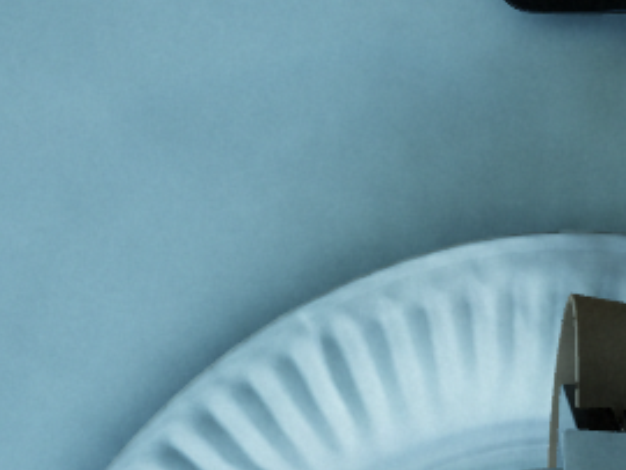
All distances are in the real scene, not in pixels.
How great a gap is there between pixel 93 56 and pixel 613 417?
13.8 cm

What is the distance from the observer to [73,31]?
0.227 metres

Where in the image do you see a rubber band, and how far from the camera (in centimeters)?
(617, 355), 15.2 centimeters

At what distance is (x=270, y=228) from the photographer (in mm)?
216

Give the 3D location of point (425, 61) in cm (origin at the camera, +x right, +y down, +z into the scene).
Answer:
(2.5, -3.9, 22.5)

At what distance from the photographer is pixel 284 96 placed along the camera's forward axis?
8.79 inches

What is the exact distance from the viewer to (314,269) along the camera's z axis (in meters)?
0.214

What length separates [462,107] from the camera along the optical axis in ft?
0.729

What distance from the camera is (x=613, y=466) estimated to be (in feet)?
0.360

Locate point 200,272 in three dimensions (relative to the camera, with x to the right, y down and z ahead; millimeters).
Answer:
(-23, 8, 214)

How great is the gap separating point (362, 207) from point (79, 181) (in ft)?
0.195

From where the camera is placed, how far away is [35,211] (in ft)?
0.715

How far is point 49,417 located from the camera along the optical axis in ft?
0.683
